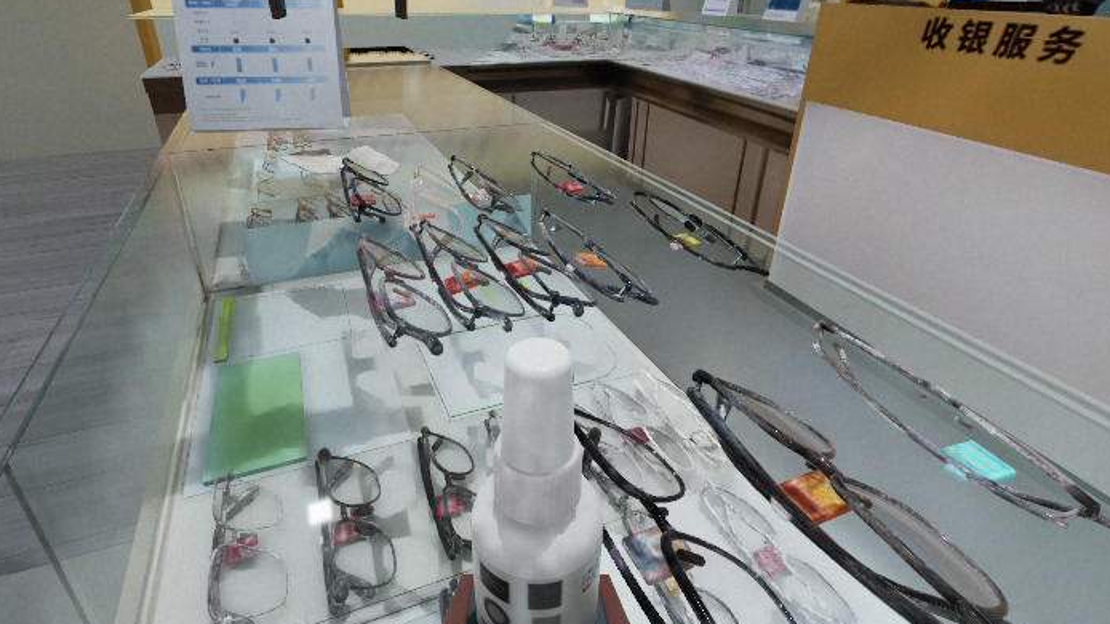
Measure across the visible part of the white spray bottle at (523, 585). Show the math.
Physical size: about 3.0 cm
Edge pixels: (475, 585), (598, 585)
Size in pixels = 598 - 475 = 123 px
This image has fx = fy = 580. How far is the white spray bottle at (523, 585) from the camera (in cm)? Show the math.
Distance from the camera = focal length * physical size / size in pixels = 580 * 3.0 / 123 = 14.1 cm
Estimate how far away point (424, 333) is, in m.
0.346
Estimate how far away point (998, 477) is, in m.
0.261
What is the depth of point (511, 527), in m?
0.133
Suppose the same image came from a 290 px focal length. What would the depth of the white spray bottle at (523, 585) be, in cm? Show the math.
Distance from the camera = focal length * physical size / size in pixels = 290 * 3.0 / 123 = 7.1 cm
